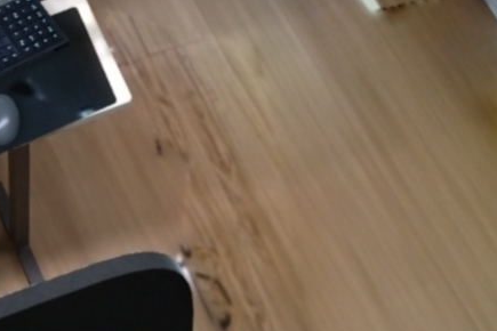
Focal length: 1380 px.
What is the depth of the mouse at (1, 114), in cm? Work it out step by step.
Actual size ≈ 8.9 cm
Opposite edges: (1, 95), (1, 145)
Size in pixels = 145 - 95 = 50 px
Distance from the camera = focal length × actual size / size in pixels = 1380 × 8.9 / 50 = 245.6 cm
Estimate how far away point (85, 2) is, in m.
2.505
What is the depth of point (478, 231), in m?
3.068
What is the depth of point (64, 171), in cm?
313.2
